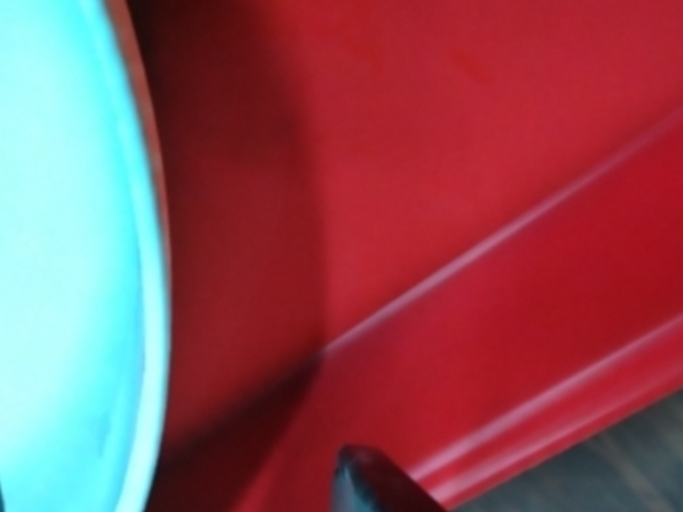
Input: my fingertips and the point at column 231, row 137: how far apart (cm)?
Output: About 3.9 cm
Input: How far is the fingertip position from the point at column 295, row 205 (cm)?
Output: About 3.7 cm
